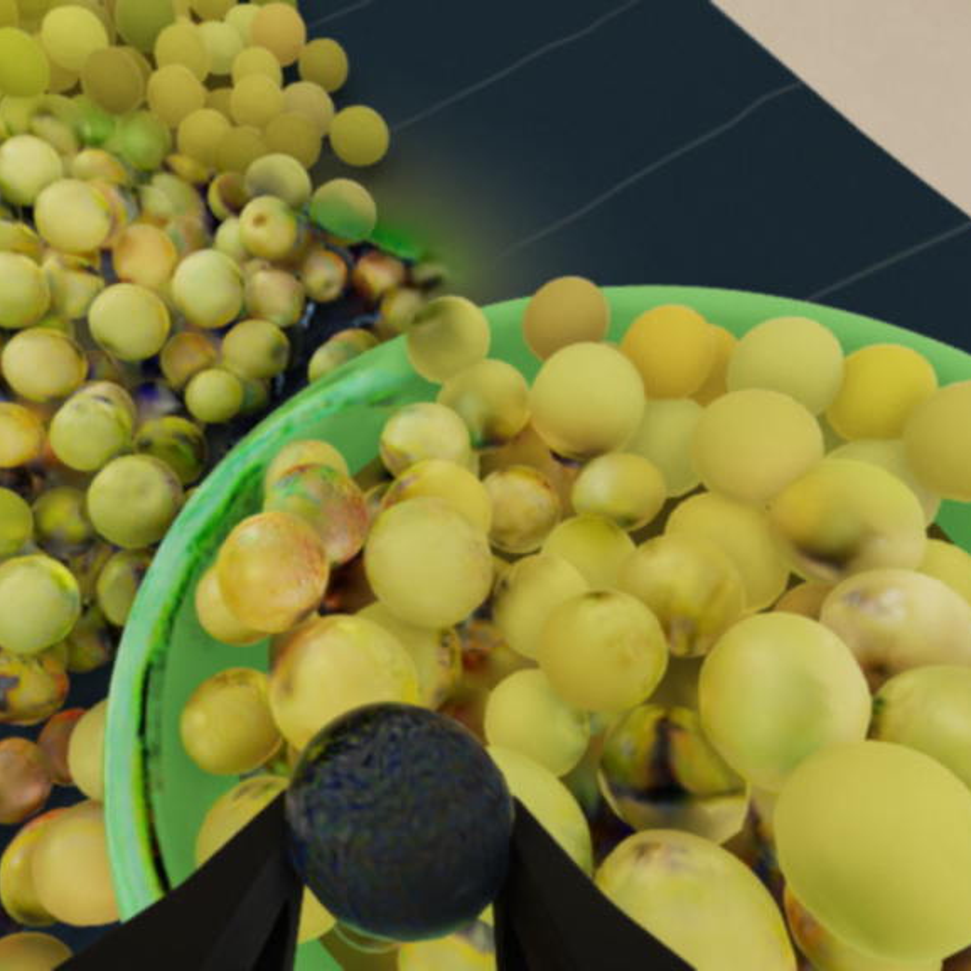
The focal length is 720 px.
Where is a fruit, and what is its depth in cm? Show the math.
Pixel: (413, 847)
Opposite edges: (284, 807), (510, 835)
Apparent size = sqrt((510 - 284)^2 + (835 - 807)^2) = 228 px
Physical size ≈ 2.8 cm
Depth = focal length * physical size / apparent size = 720 * 2.8 / 228 = 8.8 cm
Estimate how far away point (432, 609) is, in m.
0.17
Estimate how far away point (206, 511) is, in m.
0.22
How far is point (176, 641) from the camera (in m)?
0.20
